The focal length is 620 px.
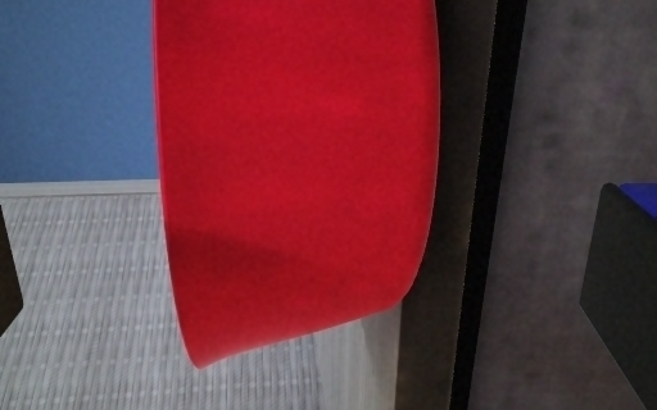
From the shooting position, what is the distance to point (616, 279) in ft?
0.248

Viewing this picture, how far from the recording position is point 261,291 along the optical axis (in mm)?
110

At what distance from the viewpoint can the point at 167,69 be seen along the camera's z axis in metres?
0.090

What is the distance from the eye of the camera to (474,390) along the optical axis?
0.553 feet

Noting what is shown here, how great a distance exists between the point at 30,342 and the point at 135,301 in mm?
80

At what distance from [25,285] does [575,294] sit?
0.460 meters

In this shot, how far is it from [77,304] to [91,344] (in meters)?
0.040

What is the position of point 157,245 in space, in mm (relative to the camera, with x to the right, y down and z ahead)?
(-147, 35, 534)

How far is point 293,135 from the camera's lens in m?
0.098

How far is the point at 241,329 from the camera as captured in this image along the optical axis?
0.386ft

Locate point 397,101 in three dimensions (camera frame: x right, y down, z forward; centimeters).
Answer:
(1.1, -1.7, 10.3)

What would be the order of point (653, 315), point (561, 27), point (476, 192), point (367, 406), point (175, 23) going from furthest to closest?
point (476, 192) → point (367, 406) → point (561, 27) → point (175, 23) → point (653, 315)

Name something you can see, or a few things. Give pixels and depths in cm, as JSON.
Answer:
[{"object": "red bowl", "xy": [325, 186], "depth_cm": 10.2}]

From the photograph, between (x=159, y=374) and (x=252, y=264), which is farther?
(x=159, y=374)

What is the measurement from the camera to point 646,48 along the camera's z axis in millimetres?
135

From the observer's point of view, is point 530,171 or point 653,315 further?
point 530,171

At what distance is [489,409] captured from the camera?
17.2 cm

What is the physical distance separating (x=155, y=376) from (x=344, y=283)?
37.5cm
